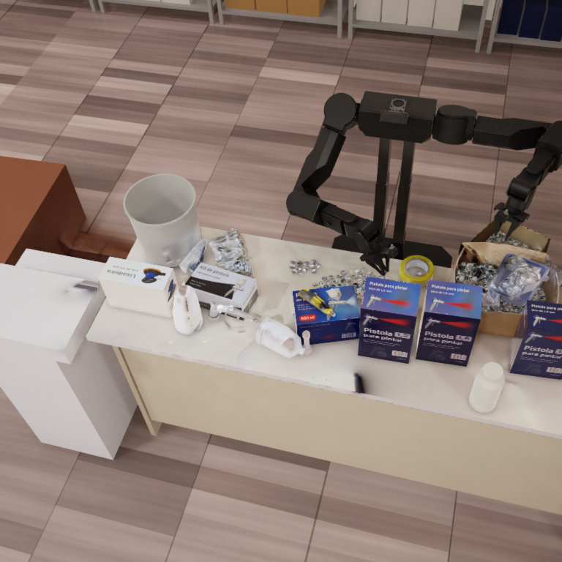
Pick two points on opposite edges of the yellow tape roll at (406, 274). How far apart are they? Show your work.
True size: about 12.2 cm
Edges: (400, 265), (433, 274)
Size in the image = sqrt((433 - 400)^2 + (274 - 265)^2) = 34 px
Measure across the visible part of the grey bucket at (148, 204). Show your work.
True size: about 24.2 cm
Edges: (135, 233), (195, 206)
Size in the image = sqrt((195 - 135)^2 + (233 - 206)^2) = 66 px
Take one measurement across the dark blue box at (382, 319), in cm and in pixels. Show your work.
True size: about 17.2 cm
Edges: (360, 316), (415, 324)
Size in the image = sqrt((415 - 360)^2 + (324 - 316)^2) = 56 px
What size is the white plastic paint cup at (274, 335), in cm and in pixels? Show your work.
True size: about 13.2 cm
Edges: (259, 327), (293, 345)
Size in the image = sqrt((293 - 259)^2 + (345 - 327)^2) = 38 px
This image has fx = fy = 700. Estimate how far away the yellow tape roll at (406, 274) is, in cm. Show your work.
Depth = focal length * true size / size in the image = 700 * 12.2 / 34 = 251.2 cm
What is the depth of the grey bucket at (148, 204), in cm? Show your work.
Depth = focal length * true size / size in the image = 700 * 24.2 / 66 = 256.7 cm
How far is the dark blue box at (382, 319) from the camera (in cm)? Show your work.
Depth = focal length * true size / size in the image = 700 * 17.2 / 56 = 215.0 cm
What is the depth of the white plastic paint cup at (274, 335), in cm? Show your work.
Depth = focal length * true size / size in the image = 700 * 13.2 / 38 = 243.2 cm
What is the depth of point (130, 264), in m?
2.47
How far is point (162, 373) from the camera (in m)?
2.79
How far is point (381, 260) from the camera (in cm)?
242.6
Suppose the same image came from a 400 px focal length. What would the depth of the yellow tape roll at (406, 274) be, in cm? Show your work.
Depth = focal length * true size / size in the image = 400 * 12.2 / 34 = 143.5 cm
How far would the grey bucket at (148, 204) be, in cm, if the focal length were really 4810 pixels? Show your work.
Depth = focal length * true size / size in the image = 4810 * 24.2 / 66 = 1763.7 cm
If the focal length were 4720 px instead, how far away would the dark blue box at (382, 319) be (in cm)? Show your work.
Depth = focal length * true size / size in the image = 4720 * 17.2 / 56 = 1449.7 cm
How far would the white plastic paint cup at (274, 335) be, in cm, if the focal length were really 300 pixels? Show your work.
Depth = focal length * true size / size in the image = 300 * 13.2 / 38 = 104.2 cm
